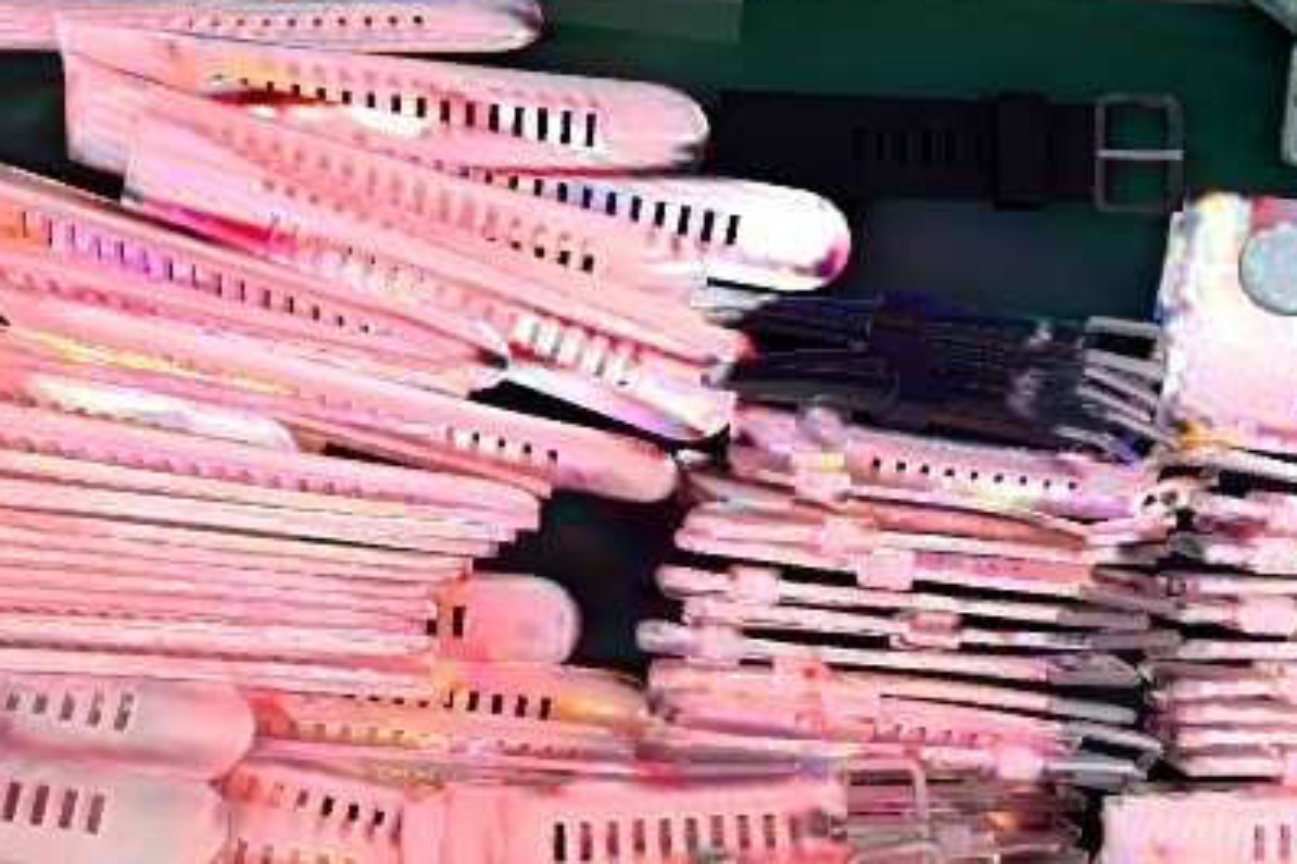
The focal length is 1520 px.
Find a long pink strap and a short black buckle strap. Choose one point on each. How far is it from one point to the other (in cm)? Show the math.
Long pink strap: pixel (141, 842), depth ≈ 26.7 cm
Short black buckle strap: pixel (760, 135), depth ≈ 30.7 cm
Difference in the image plane ≈ 17.4 cm
Depth difference = 30.7 - 26.7 = 4.0 cm
Distance = √(difference in the image plane² + depth difference²) = √(17.4² + 4.0²) = 17.9 cm
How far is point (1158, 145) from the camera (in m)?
0.316
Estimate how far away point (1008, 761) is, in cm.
28.5
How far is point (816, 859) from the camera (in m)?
0.274
